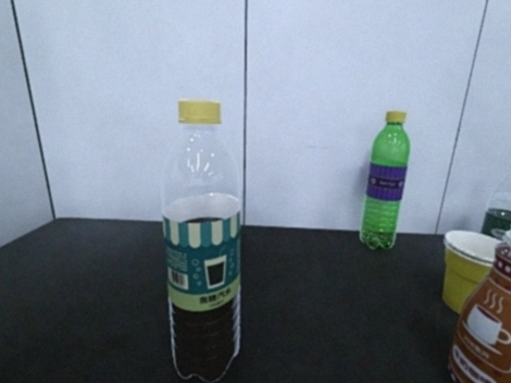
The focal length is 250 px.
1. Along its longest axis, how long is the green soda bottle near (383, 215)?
22.0 centimeters
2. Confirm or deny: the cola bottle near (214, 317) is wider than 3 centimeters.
Yes
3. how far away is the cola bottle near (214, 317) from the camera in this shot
19.8 centimeters
